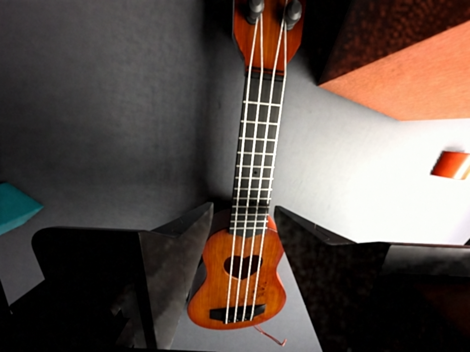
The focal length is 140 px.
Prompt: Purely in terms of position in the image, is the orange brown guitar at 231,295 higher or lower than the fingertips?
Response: The orange brown guitar at 231,295 is lower in the image.

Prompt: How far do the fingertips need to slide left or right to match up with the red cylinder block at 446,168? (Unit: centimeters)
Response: About 22.8 cm right, I think.

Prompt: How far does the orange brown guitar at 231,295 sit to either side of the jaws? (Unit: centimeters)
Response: That's 1.0 cm left.

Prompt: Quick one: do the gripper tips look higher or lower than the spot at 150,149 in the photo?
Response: The gripper tips are lower in the photo.

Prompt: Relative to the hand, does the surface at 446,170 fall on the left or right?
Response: Right, no doubt.

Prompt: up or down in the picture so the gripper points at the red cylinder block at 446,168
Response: Needs to go up.

